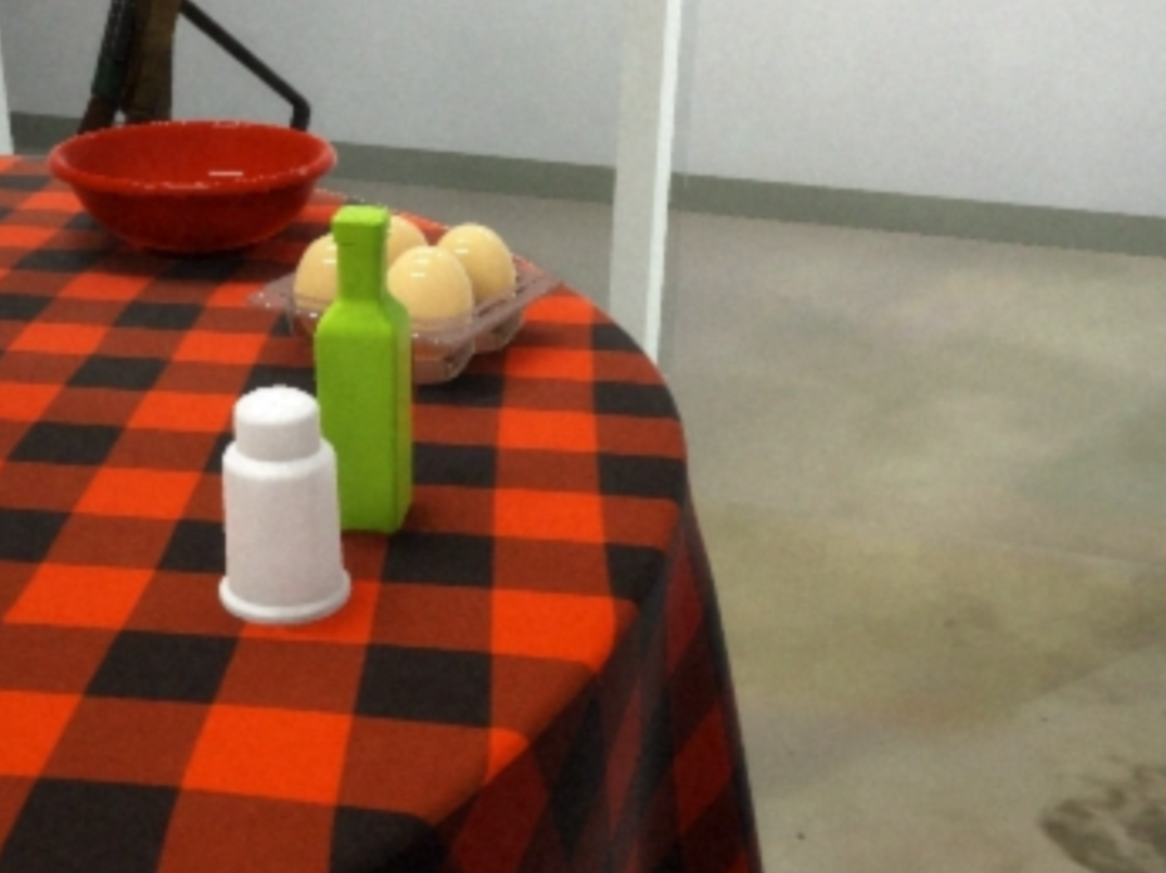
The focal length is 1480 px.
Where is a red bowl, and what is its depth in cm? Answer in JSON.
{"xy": [173, 176], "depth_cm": 91.8}
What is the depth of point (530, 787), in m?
0.451
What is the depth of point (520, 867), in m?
0.456
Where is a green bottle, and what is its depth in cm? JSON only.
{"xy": [382, 429], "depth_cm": 53.1}
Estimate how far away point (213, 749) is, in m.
0.428
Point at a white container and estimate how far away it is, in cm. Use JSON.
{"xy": [294, 473], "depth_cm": 47.2}
